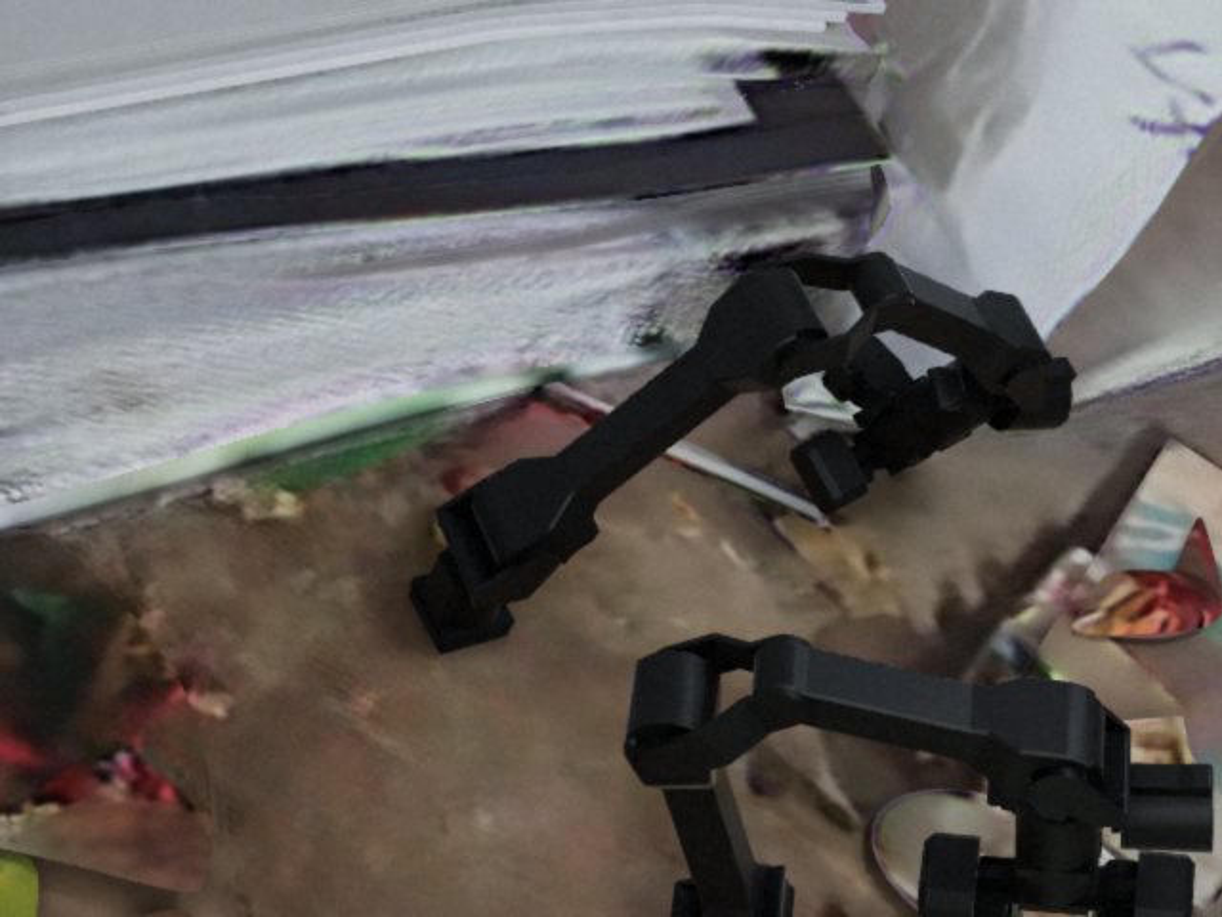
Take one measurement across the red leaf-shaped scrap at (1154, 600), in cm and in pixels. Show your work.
True size ≈ 7.2 cm
Endpoints: (1135, 569), (1177, 636)
Size in the image = √((1177 - 1135)² + (636 - 569)²) = 79 px
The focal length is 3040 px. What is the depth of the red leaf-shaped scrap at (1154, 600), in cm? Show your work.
Depth = focal length · true size / size in the image = 3040 · 7.2 / 79 = 277.1 cm
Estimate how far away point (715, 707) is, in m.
1.979
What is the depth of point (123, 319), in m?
2.246
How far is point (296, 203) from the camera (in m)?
2.252
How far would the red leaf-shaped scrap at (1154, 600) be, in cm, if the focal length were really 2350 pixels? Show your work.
Depth = focal length · true size / size in the image = 2350 · 7.2 / 79 = 214.2 cm
